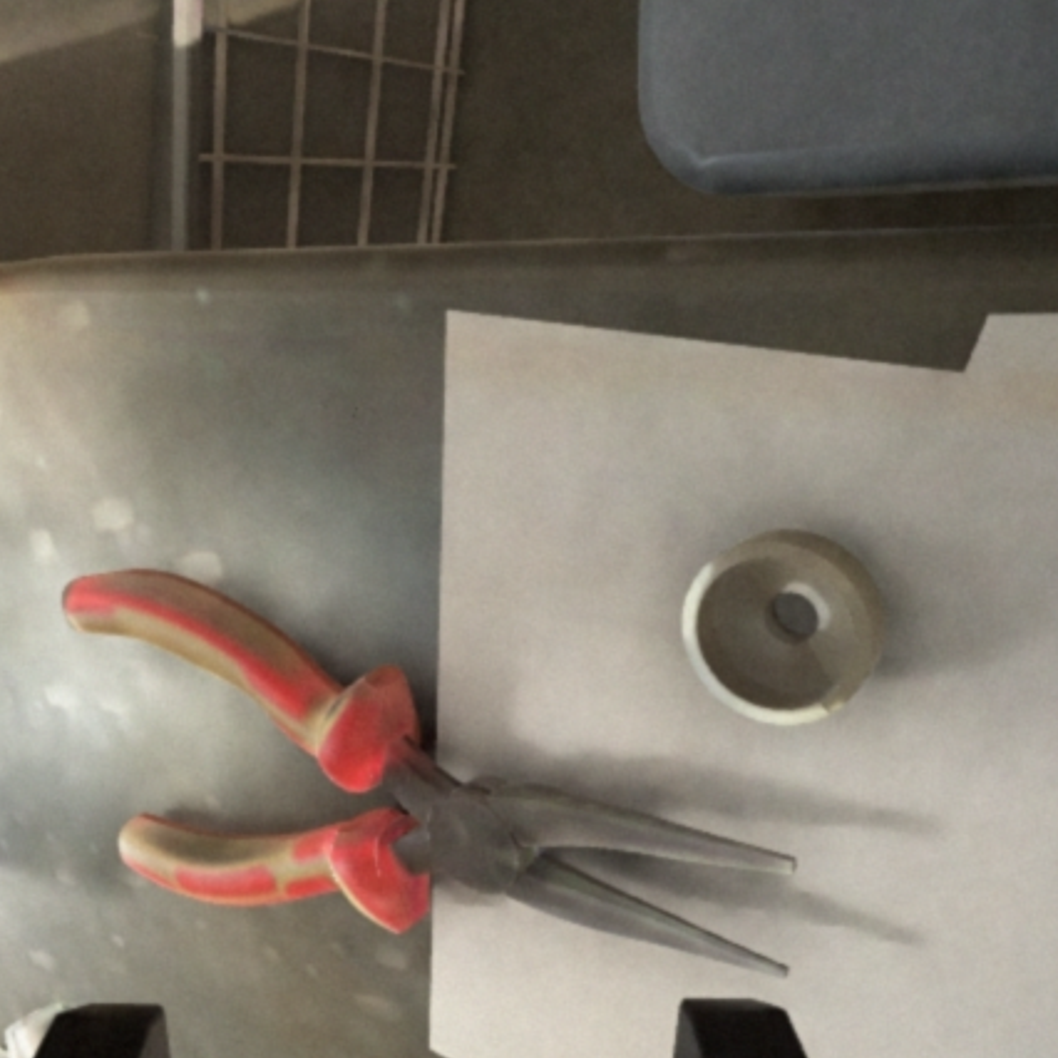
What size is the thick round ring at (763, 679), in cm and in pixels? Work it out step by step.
Real size: about 2.5 cm
Edge pixels: (714, 695), (854, 555)
Apparent size = sqrt((854 - 714)^2 + (695 - 555)^2) = 198 px
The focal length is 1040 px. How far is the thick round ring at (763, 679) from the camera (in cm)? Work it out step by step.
Distance = focal length * real size / apparent size = 1040 * 2.5 / 198 = 13.1 cm
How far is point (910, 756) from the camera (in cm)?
13.8
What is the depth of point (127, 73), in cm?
110.1
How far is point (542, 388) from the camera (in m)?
0.151
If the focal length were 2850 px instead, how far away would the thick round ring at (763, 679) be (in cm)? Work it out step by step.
Distance = focal length * real size / apparent size = 2850 * 2.5 / 198 = 36.0 cm
